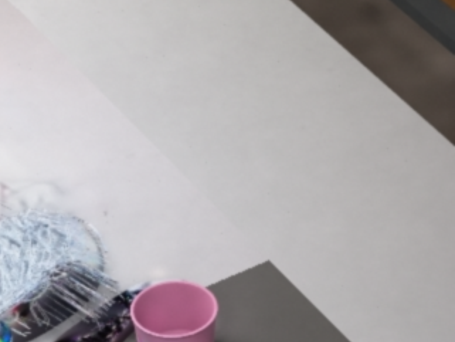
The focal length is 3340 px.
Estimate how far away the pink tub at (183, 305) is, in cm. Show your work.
Real size ≈ 10.0 cm
Edges: (134, 329), (215, 329)
Size in the image = 215 - 134 = 81 px
Depth = focal length * real size / size in the image = 3340 * 10.0 / 81 = 412.3 cm
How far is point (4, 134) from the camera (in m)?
4.58
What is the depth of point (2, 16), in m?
4.79
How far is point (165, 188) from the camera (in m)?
4.45
